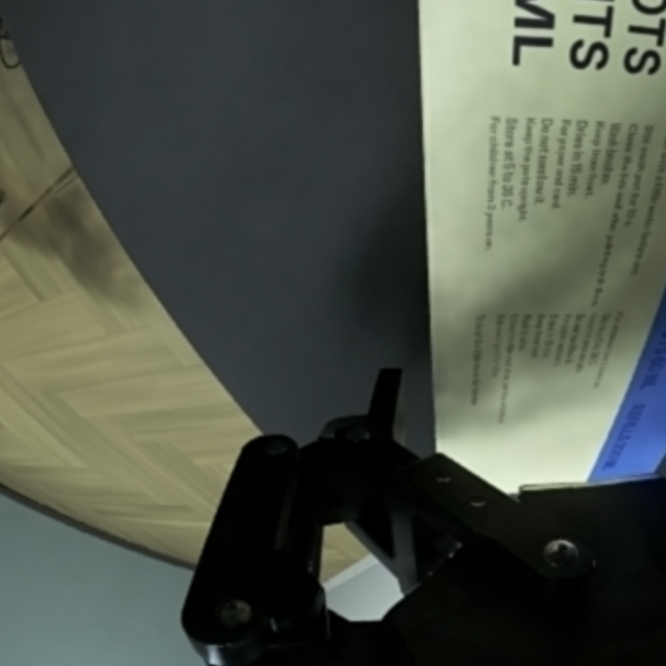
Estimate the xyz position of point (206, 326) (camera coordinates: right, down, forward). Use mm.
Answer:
(-46, -2, 181)

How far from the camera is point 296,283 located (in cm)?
15.9

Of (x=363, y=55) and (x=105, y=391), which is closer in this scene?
(x=363, y=55)

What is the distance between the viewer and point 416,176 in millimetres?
125

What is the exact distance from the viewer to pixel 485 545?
0.238 feet

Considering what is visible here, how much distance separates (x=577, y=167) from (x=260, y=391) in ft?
0.520

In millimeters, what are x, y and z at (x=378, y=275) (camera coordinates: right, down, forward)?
(14, -17, 151)

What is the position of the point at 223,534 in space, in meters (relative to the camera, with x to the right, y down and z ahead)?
(-0.021, 0.036, 0.086)

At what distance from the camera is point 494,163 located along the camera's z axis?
7.3 cm

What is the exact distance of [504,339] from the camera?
10.1cm

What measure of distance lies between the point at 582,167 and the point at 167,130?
0.106 meters

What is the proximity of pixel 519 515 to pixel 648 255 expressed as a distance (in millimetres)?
53

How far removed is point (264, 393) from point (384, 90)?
13.1 centimetres

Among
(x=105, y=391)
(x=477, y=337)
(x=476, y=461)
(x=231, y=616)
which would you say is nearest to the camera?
(x=231, y=616)

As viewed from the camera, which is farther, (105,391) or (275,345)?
(105,391)

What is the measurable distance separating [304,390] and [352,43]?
13.1cm

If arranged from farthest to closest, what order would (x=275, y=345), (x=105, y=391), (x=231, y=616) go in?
(x=105, y=391), (x=275, y=345), (x=231, y=616)

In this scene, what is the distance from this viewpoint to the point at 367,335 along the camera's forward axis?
6.73 inches

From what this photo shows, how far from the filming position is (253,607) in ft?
0.228

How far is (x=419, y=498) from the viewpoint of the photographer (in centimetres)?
8.6

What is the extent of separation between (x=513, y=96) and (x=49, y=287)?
1.583 meters

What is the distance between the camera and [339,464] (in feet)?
0.374

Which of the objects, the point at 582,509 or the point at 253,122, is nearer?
the point at 582,509
